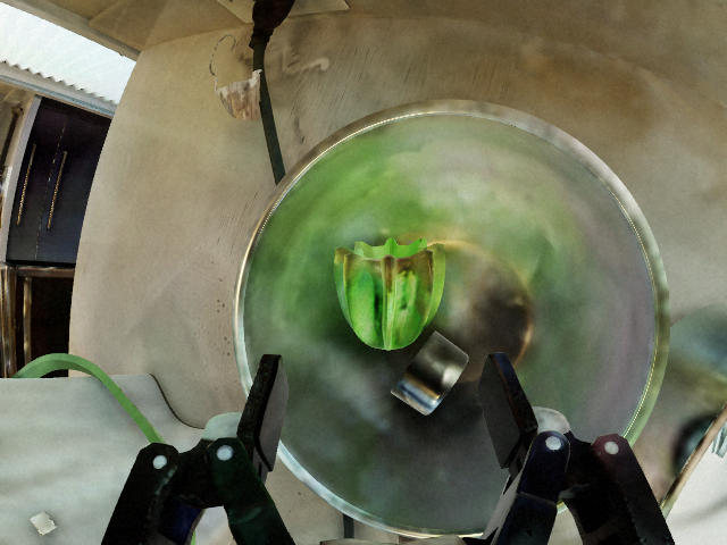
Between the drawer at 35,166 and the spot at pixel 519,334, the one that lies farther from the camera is the drawer at 35,166.
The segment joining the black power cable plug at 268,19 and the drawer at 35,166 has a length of 149.5 centimetres.
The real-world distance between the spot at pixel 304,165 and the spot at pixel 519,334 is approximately 14.9 centimetres.
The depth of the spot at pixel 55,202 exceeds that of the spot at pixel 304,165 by 91.0 centimetres.
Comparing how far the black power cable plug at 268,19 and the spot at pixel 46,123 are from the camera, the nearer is the black power cable plug at 268,19.
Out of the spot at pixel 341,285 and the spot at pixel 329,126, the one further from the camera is the spot at pixel 329,126.
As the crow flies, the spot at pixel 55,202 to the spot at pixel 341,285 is 161.9 centimetres.
